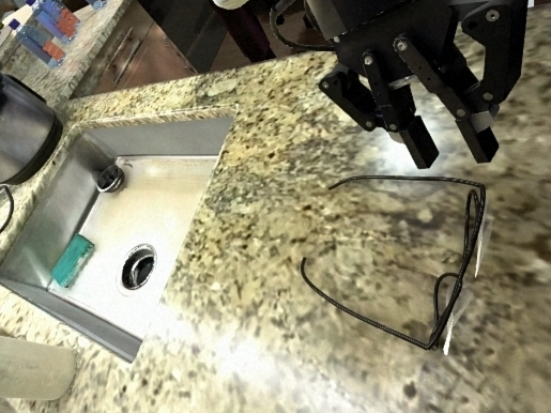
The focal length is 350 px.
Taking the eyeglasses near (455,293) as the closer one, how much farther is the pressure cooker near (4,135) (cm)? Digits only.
40.7
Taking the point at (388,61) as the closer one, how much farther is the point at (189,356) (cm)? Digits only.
15.3
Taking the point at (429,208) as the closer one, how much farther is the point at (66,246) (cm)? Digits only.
48.3
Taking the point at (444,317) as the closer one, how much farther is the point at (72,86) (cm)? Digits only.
70.5
